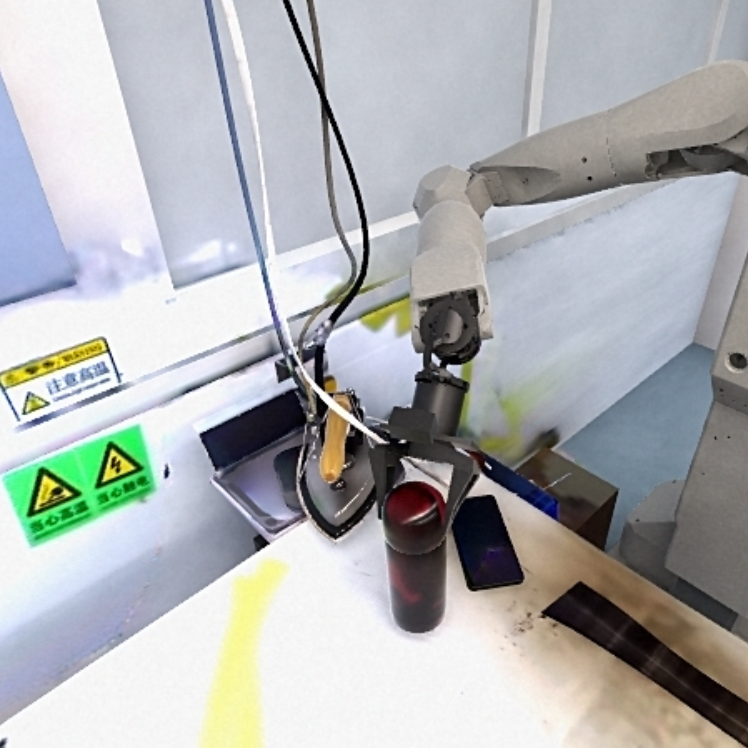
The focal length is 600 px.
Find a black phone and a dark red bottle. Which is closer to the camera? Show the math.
Black phone: at (492, 550), depth ≈ 82.8 cm
Dark red bottle: at (427, 562), depth ≈ 64.8 cm
Depths: 64.8 < 82.8
Answer: dark red bottle
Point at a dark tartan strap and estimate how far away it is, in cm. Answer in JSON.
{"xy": [588, 615], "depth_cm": 75.2}
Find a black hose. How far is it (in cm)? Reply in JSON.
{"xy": [325, 327], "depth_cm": 91.0}
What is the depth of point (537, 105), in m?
1.379
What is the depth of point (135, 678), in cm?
69.0
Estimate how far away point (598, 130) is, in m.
0.868
